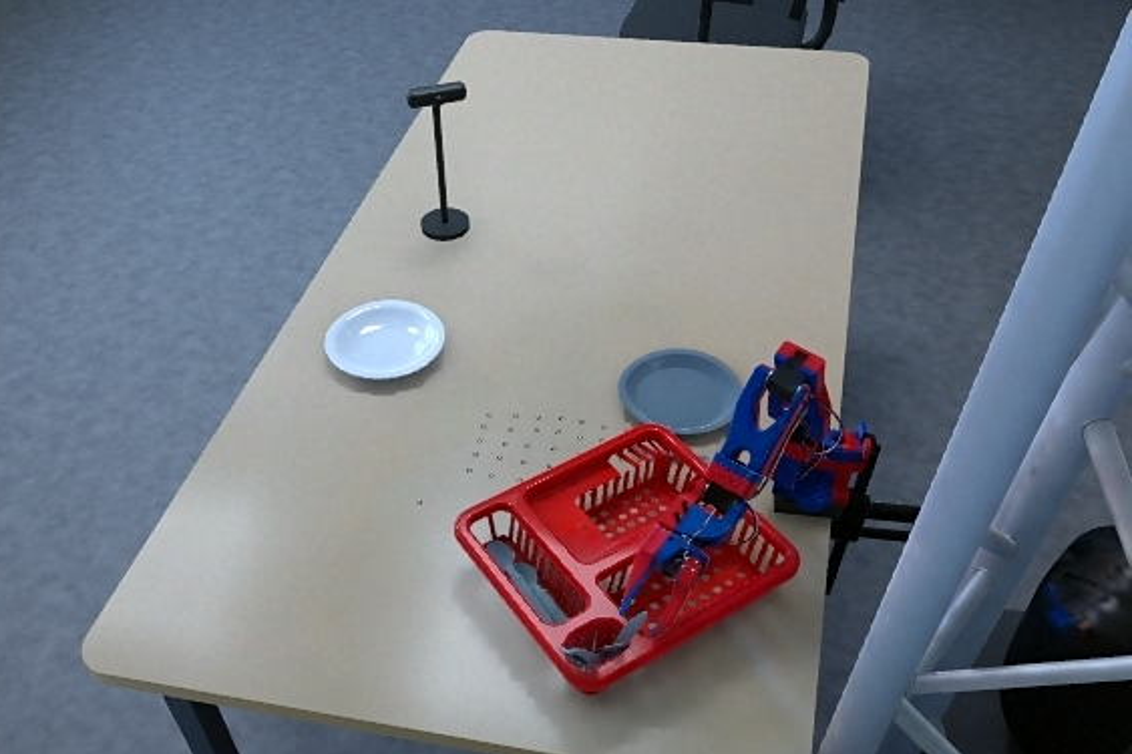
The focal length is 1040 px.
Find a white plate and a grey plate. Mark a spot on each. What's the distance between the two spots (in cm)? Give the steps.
White plate: at (395, 328), depth ≈ 151.8 cm
Grey plate: at (650, 387), depth ≈ 141.8 cm
Gap across the image ≈ 37.0 cm
Depth gap = 151.8 - 141.8 = 10.0 cm
Straight-line distance = √(gap across the image² + depth gap²) = √(37.0² + 10.0²) = 38.3 cm
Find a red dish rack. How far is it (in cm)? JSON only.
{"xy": [574, 559], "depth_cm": 114.1}
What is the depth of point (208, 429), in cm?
245.8
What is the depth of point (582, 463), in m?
1.241
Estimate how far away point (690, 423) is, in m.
1.368
